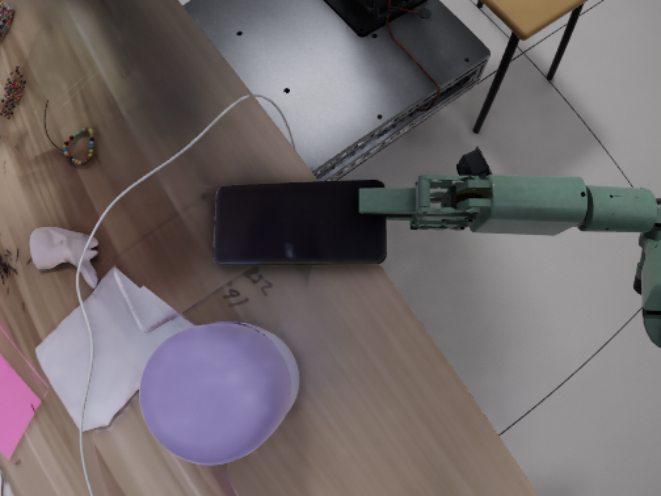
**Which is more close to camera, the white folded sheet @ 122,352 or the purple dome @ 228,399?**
The purple dome

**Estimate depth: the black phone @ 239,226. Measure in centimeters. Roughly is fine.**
44 centimeters

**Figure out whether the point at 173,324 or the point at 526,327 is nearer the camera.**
The point at 173,324

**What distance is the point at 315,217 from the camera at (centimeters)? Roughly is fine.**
43 centimeters

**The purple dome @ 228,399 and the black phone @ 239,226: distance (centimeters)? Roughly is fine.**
20 centimeters

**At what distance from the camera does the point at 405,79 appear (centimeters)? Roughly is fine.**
86 centimeters

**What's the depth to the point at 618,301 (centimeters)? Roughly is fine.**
111 centimeters

